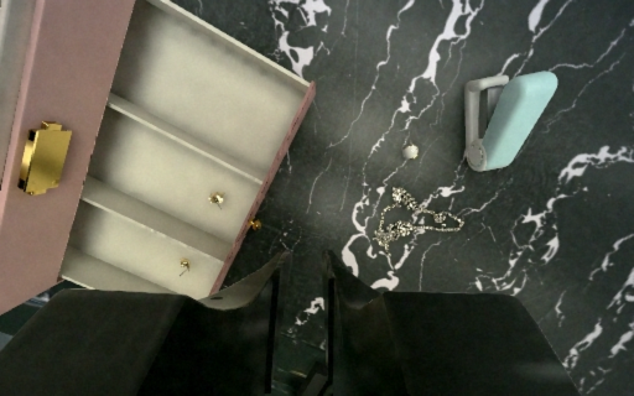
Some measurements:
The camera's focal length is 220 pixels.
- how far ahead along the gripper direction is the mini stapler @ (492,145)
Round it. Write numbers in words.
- Six centimetres
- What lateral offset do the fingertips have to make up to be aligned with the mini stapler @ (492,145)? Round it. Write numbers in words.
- Right: thirteen centimetres
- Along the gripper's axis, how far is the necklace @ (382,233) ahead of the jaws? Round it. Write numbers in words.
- Four centimetres
